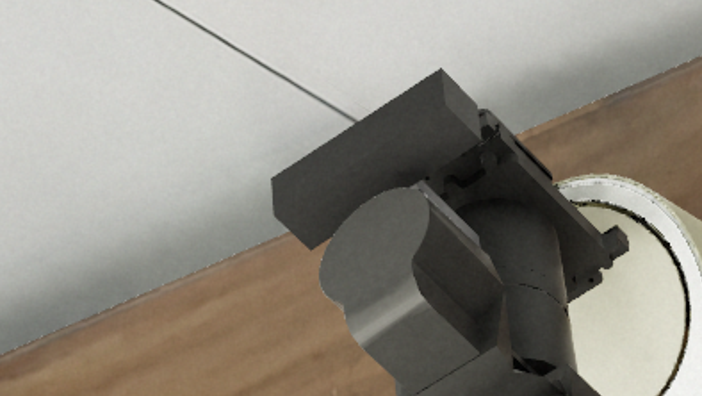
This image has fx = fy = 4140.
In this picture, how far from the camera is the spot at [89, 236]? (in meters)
2.33
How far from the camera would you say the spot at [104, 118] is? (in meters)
2.21
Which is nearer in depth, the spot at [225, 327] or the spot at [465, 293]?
spot at [465, 293]
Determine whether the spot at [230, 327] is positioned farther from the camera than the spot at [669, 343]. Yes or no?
yes
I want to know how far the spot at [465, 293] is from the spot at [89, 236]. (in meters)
0.69
